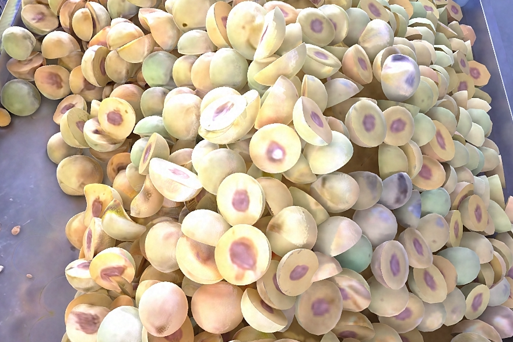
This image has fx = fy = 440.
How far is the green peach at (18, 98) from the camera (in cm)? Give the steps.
Actual size ≈ 6.4 cm
Endpoints: (7, 110), (33, 84)
Size in the image = sqrt((33 - 7)^2 + (110 - 84)^2) = 37 px
Distance from the camera = focal length * actual size / size in the image = 440 * 6.4 / 37 = 76.1 cm
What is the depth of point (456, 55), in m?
0.90
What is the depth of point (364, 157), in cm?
66.8
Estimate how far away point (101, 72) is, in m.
0.79
